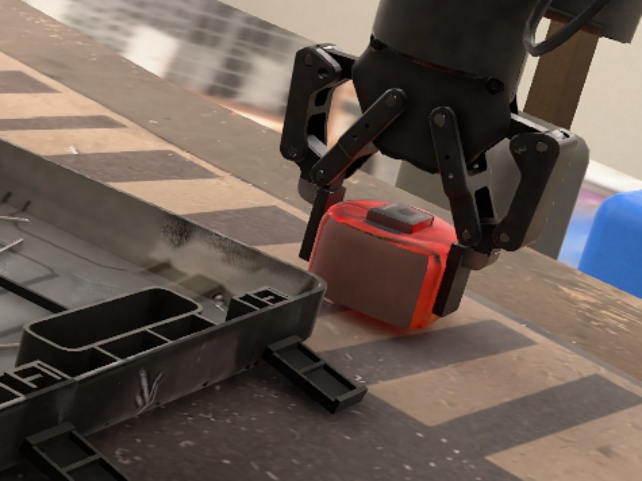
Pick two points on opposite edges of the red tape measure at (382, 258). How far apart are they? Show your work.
Real size ≈ 6.5 cm
Endpoints: (314, 240), (442, 275)
Size in the image = sqrt((442 - 314)^2 + (275 - 240)^2) = 133 px
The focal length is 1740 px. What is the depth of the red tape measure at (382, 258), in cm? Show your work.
Depth = focal length * real size / size in the image = 1740 * 6.5 / 133 = 85.0 cm
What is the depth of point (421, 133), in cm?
83.1
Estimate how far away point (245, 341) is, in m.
0.734
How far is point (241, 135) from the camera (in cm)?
114.7
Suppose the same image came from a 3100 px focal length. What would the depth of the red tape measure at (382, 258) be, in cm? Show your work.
Depth = focal length * real size / size in the image = 3100 * 6.5 / 133 = 151.5 cm
